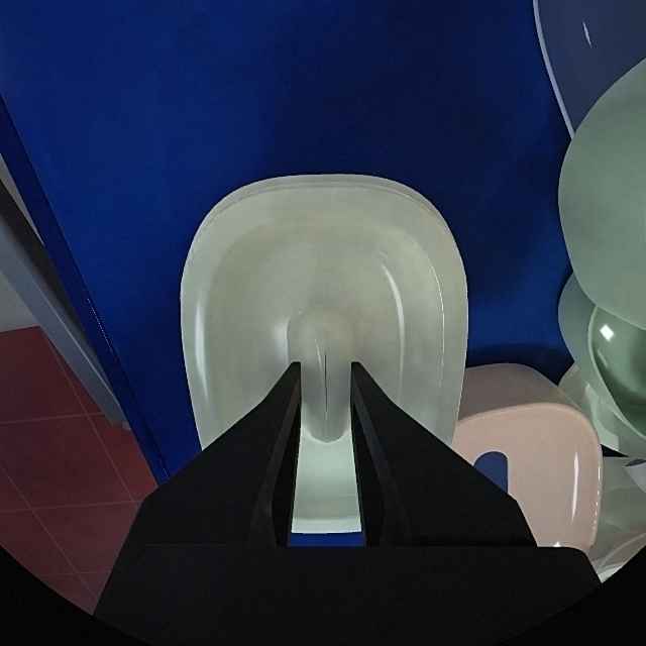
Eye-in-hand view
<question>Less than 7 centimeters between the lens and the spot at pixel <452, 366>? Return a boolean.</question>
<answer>False</answer>
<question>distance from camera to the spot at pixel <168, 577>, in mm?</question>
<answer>About 50 millimeters</answer>
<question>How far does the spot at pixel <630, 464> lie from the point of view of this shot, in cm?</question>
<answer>About 20.3 centimeters</answer>
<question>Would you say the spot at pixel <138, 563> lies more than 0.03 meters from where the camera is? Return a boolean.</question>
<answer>True</answer>
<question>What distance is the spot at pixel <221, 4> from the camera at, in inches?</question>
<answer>About 5.1 inches</answer>
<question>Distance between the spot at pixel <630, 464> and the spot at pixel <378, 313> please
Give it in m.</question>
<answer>About 0.190 meters</answer>
